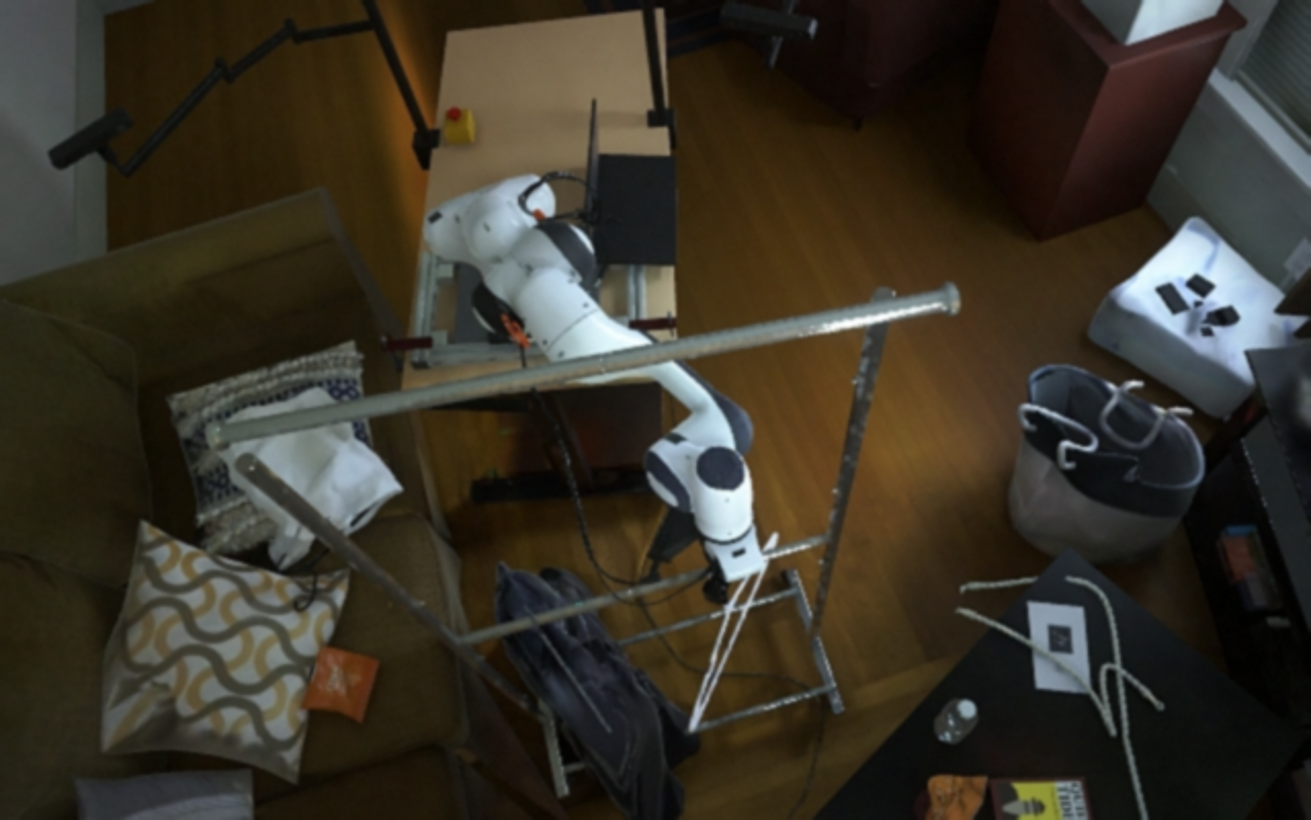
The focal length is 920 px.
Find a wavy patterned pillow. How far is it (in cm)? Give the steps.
Location: (193, 683)
Edge pixels: (111, 633), (306, 680)
Size in the image = √((306 - 111)² + (680 - 633)²) = 201 px
True size ≈ 39.4 cm
Distance = focal length · true size / size in the image = 920 · 39.4 / 201 = 180.3 cm
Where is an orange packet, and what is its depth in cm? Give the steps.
Location: (343, 673)
Edge pixels: (332, 711), (349, 652)
Size in the image = √((349 - 332)² + (711 - 652)²) = 61 px
True size ≈ 12.7 cm
Distance = focal length · true size / size in the image = 920 · 12.7 / 61 = 191.5 cm
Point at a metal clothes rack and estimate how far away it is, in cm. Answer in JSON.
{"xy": [363, 406], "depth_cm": 96.7}
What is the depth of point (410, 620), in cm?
206.0
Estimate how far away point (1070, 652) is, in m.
1.91
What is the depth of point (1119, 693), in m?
1.85
